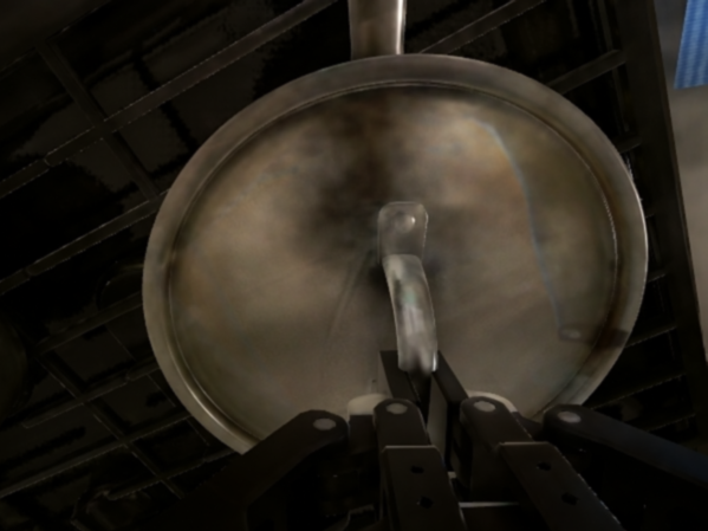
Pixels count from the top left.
**Question:** how much sideways and how much vertical for the gripper to target the black stovetop located at x=10, y=26
Spell it out.
**Answer:** one hundred ninety millimetres left, one hundred thirty-six millimetres up

**Question:** What's the approach-axis offset to the black stovetop located at x=10, y=26 from the fingertips? Spell it out.
**Answer:** one hundred thirty-four millimetres

